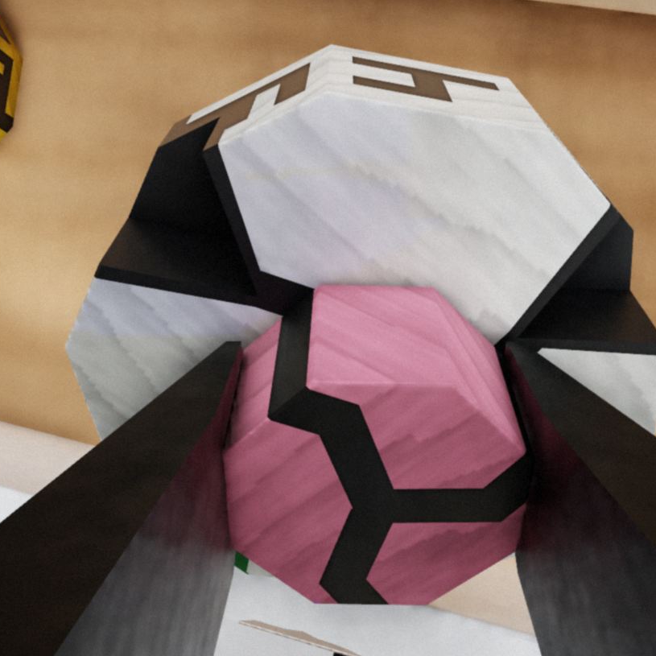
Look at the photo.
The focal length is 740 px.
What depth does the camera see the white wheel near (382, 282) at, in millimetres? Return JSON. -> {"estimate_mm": 71}
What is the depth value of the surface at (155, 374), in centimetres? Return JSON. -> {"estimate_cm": 7.7}
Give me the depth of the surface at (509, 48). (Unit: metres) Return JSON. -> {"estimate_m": 0.180}
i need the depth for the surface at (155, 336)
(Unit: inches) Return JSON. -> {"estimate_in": 2.9}
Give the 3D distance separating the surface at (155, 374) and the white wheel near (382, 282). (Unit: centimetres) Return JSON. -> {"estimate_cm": 2.5}
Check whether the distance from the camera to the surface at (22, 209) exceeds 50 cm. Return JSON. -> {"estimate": false}
